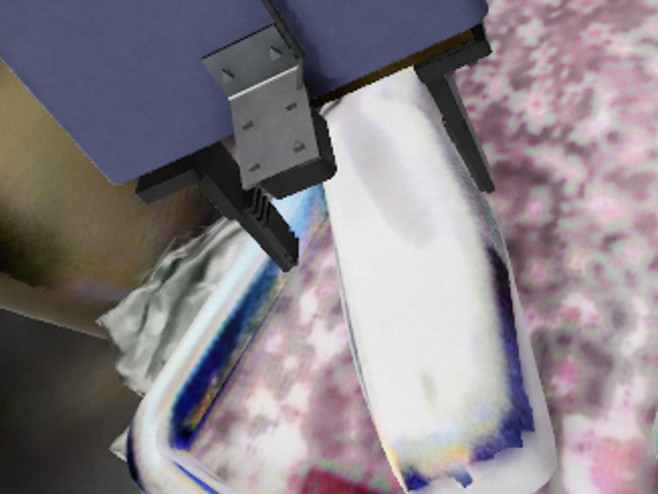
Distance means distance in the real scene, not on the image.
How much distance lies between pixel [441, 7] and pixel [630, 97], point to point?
about 19 cm
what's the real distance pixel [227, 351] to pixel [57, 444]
about 93 cm
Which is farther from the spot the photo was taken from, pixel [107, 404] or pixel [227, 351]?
pixel [107, 404]
